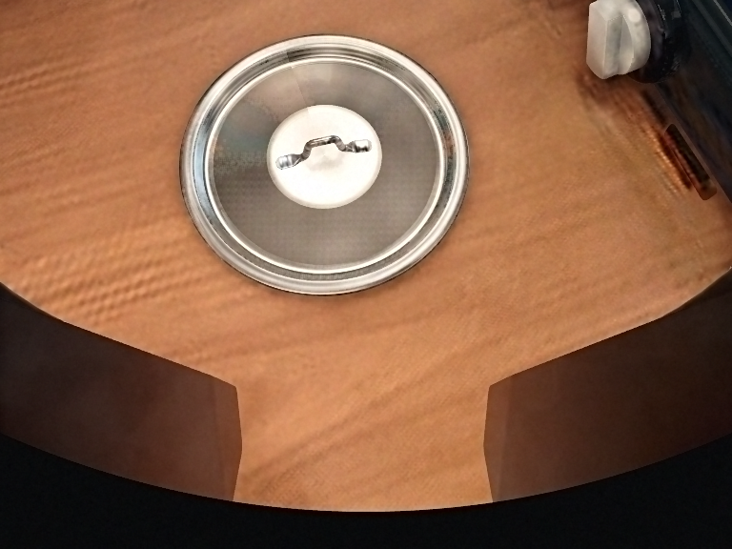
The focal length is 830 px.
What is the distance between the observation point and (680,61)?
0.910 ft

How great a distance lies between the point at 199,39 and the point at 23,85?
0.216 ft

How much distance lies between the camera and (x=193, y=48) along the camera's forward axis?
306mm

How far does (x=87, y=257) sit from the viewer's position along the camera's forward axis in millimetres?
279

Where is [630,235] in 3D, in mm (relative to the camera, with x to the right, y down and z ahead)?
(90, -13, 281)

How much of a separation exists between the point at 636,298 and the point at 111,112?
194 millimetres

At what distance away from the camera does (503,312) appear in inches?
10.72

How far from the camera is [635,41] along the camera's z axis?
0.902 feet

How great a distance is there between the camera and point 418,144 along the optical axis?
0.951 ft

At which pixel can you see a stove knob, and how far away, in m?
(623, 51), 0.282 m

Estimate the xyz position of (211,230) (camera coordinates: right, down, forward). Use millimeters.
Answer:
(-52, -15, 278)

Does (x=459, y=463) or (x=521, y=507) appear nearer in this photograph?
(x=521, y=507)

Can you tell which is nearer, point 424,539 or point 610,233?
point 424,539

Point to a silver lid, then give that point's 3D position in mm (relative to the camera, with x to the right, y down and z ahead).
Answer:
(277, 183), at (-30, -31, 283)

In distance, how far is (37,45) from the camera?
1.005 feet

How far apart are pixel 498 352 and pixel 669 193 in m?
0.083

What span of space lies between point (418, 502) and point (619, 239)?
0.110m

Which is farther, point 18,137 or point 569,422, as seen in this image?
point 18,137

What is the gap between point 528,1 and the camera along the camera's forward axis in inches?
12.26
